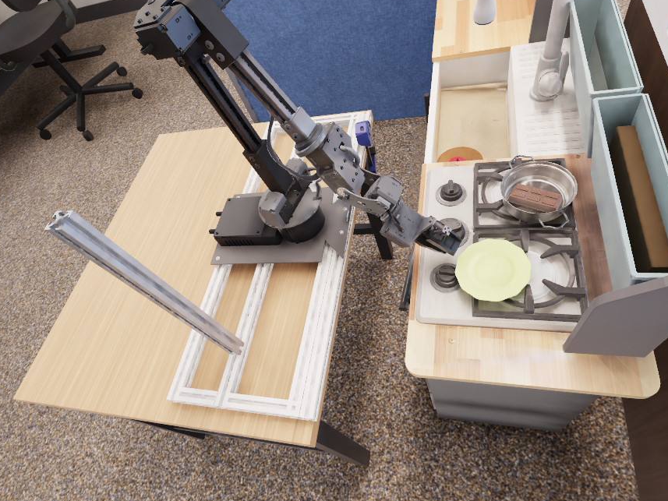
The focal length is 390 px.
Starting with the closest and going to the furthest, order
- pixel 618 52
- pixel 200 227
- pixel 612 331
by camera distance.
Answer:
pixel 612 331, pixel 618 52, pixel 200 227

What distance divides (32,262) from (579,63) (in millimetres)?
2072

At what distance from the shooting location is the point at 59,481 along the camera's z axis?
114.9 centimetres

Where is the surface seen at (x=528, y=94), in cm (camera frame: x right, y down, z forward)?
(36.6, -29.2, 74.5)

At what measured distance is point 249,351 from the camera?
60.9 cm

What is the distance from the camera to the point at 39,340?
4.868 ft

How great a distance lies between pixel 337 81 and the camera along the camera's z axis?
1.47 metres

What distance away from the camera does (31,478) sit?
3.870 ft

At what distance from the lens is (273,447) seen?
3.389 feet

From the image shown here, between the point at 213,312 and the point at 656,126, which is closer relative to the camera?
the point at 656,126

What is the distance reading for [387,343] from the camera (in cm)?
110.4

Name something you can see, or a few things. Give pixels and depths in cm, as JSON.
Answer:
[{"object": "brown chocolate bar", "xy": [545, 196], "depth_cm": 56.2}, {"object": "yellow green plate", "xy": [489, 266], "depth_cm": 53.9}, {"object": "faucet lever", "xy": [553, 83], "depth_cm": 66.7}]

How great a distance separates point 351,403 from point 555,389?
25.94 inches

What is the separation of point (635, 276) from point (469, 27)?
773 mm

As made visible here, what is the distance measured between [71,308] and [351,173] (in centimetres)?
62.9

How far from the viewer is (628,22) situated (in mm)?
892

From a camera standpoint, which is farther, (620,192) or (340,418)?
(340,418)

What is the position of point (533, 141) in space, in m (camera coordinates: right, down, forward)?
(0.344, -0.187, 0.679)
